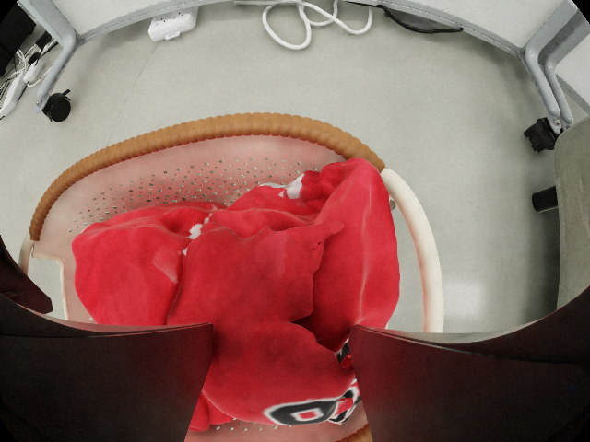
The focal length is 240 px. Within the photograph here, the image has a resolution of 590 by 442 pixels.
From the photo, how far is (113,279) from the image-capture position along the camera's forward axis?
0.334 feet

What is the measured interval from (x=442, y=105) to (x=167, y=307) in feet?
1.378

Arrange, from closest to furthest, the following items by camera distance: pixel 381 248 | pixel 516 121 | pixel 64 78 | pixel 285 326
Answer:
pixel 285 326 → pixel 381 248 → pixel 516 121 → pixel 64 78

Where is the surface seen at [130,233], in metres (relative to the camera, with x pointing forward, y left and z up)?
(0.111, 0.089, -0.007)

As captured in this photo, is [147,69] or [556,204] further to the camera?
[147,69]

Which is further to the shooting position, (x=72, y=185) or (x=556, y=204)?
(x=556, y=204)

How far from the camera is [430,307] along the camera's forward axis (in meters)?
0.106

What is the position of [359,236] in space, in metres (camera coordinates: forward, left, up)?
(0.094, -0.025, -0.006)

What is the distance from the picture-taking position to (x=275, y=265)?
0.303 ft

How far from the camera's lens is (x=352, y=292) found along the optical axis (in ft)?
0.298

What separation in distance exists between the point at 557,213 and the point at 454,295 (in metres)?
0.317

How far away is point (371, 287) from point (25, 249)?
0.866ft

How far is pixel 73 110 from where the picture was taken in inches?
12.55

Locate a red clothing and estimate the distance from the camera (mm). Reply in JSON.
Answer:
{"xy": [312, 283], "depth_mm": 91}

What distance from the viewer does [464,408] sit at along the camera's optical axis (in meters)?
0.023

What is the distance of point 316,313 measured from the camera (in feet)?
0.292

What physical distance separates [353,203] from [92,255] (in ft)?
0.440

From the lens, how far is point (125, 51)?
0.340m
